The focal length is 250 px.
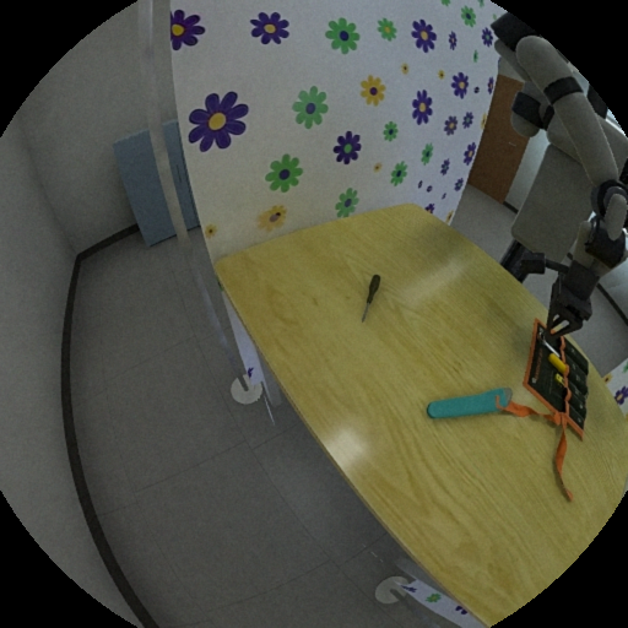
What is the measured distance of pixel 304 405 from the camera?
11.12 inches

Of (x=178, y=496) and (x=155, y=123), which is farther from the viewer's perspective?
(x=178, y=496)

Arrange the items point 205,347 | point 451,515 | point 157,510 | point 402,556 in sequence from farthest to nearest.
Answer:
point 205,347 → point 157,510 → point 402,556 → point 451,515

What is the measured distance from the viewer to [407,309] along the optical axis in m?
0.385

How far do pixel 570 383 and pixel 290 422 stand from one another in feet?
3.125

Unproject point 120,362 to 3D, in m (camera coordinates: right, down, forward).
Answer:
(-1.041, 0.261, 1.035)

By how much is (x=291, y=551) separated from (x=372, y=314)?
0.925 metres

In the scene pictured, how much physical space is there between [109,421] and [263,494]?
818 mm

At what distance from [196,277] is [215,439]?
2.383 ft

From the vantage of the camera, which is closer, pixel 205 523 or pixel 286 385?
pixel 286 385

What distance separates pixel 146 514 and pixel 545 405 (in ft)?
4.335

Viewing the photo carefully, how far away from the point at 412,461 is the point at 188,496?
94.8cm

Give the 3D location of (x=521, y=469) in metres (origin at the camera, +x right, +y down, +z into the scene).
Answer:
(0.297, 0.222, 0.215)

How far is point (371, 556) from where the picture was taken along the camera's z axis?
602 mm

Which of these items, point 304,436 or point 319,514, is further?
point 304,436

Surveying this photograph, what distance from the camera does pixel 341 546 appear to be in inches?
24.96

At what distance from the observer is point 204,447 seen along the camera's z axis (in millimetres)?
850

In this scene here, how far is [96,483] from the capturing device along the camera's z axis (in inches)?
24.63

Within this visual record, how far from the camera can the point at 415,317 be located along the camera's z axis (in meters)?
0.377

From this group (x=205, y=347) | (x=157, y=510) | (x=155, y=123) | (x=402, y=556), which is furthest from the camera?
(x=205, y=347)

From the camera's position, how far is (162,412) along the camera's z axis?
35.98 inches

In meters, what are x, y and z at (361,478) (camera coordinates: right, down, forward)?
(0.052, 0.182, 0.229)

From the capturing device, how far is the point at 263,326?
350 mm
